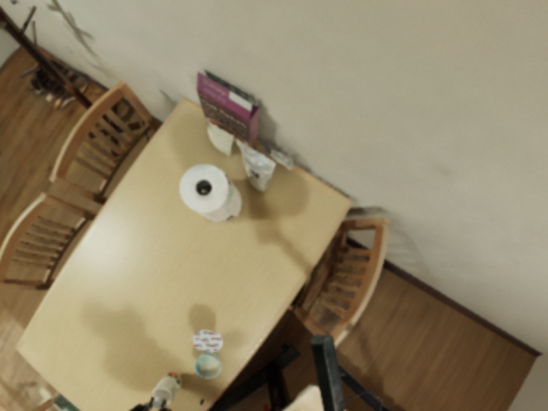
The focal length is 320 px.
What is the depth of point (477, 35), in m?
0.29
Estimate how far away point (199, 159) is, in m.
1.14
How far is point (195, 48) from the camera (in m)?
0.81
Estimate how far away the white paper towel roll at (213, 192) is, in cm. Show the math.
Physical size ≈ 12.3 cm
Edge pixels: (194, 211), (228, 178)
Apparent size = sqrt((228 - 194)^2 + (211 - 178)^2) = 47 px
Distance = focal length * physical size / apparent size = 320 * 12.3 / 47 = 83.7 cm
